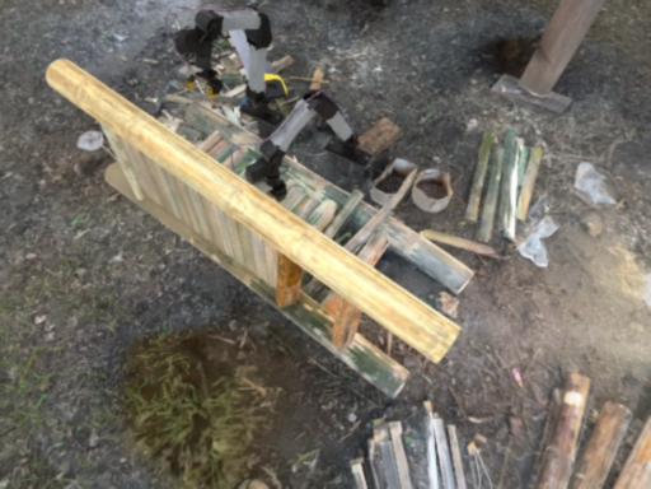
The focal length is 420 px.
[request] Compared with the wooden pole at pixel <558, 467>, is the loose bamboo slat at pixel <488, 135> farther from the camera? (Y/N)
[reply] Y.
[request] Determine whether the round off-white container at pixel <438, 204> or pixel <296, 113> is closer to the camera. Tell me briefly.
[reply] Pixel <296, 113>.
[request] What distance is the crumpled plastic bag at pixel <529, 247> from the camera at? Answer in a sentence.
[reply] I'd say 5.7 ft.
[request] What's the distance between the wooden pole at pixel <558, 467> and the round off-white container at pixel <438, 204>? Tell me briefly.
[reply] 3.4 ft or so.
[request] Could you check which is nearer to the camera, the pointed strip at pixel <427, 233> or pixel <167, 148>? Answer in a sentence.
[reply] It looks like pixel <167, 148> is nearer.
